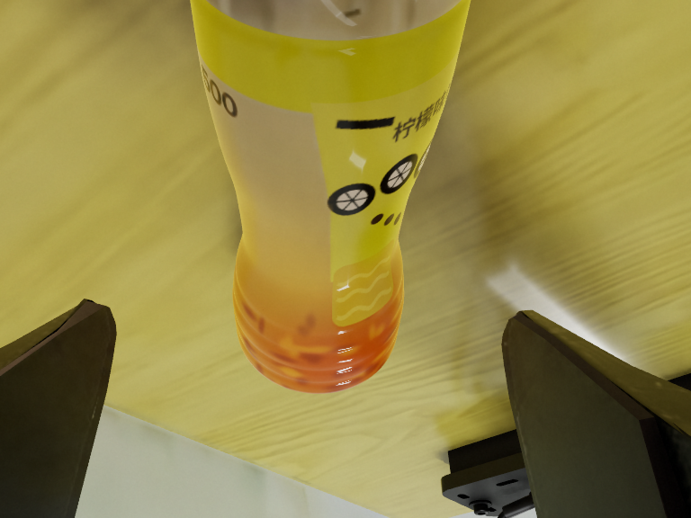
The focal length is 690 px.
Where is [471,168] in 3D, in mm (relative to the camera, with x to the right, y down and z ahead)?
(48, -35, 266)

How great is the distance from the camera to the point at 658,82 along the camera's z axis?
237 millimetres

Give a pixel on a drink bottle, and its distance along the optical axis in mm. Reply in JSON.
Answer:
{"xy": [332, 309], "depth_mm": 229}

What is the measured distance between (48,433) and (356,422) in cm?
34.0

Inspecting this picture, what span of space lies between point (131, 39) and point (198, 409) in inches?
10.41

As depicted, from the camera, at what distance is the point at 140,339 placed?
35.7 centimetres

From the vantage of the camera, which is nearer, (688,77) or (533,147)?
(688,77)

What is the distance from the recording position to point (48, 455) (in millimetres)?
114

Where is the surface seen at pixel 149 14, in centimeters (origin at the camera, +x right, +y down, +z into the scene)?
(-6.1, -7.6, 21.0)

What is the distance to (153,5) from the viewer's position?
0.21 meters

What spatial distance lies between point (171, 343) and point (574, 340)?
0.27 m

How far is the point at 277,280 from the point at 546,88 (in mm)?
112

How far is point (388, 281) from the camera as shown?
0.778 feet

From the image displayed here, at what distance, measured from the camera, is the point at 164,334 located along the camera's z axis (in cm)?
35.4

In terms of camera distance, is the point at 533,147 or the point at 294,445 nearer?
the point at 533,147

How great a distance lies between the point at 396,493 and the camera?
54.2cm

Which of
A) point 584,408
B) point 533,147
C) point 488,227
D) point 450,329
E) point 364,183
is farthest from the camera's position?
point 450,329

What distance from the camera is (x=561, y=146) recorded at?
0.847 feet
